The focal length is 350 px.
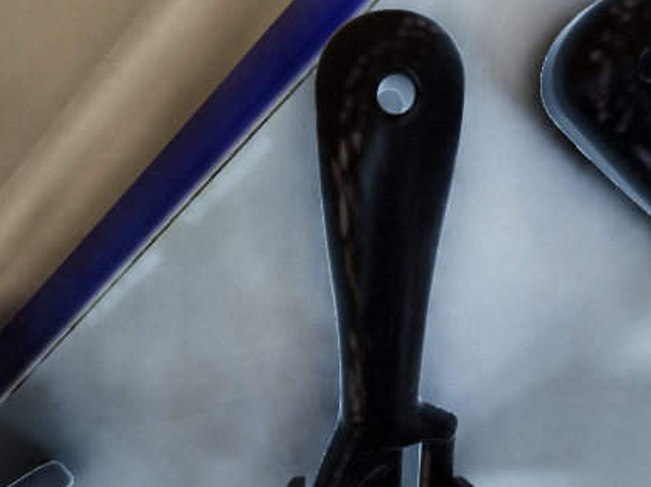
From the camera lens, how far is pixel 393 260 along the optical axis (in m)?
0.06

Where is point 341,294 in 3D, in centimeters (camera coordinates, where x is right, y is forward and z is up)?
(0.4, 6.6, -1.1)

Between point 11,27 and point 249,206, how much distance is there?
4.6cm

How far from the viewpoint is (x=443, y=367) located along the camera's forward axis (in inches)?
3.43

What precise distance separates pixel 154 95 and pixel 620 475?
14.9cm

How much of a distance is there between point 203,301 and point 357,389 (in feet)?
0.14

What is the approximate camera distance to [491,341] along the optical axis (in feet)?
0.28

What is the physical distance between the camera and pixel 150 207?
0.266 feet

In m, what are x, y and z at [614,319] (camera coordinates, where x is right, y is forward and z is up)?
(0.071, 0.084, -0.020)

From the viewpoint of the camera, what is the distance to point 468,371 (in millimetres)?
87

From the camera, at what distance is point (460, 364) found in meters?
0.09

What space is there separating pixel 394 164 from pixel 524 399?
2.95 inches

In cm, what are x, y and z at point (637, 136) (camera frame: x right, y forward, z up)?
(5.7, 6.4, 1.8)

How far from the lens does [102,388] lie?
9.0cm

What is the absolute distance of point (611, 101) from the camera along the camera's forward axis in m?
0.06

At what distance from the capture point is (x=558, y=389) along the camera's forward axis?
0.09 m
